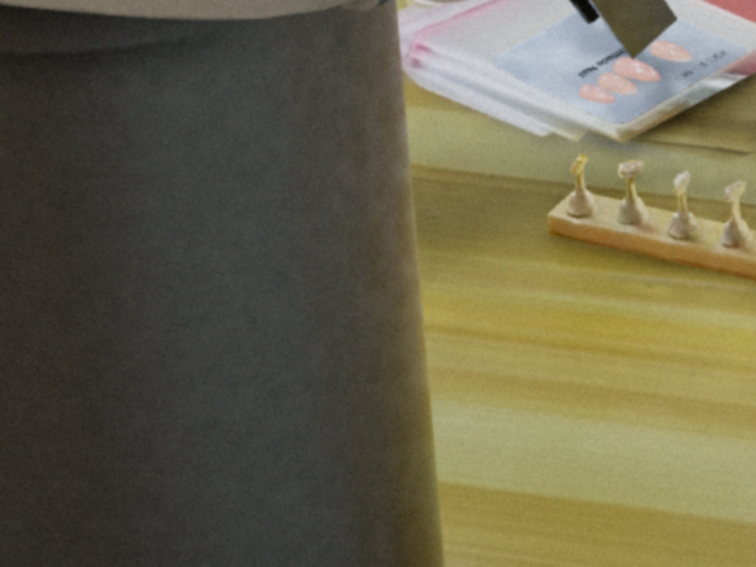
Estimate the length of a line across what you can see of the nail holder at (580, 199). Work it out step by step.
Real span ≈ 2.5 cm
Edges: (581, 153), (581, 219)
Span in the image = 219 - 153 = 66 px
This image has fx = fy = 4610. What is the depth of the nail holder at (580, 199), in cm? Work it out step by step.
Distance from the camera = focal length * real span / span in the image = 4610 * 2.5 / 66 = 174.6 cm
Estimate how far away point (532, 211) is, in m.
1.742
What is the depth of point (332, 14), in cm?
109.0
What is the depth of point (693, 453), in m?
1.587
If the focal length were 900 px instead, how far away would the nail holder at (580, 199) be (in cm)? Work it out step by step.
Distance from the camera = focal length * real span / span in the image = 900 * 2.5 / 66 = 34.1 cm
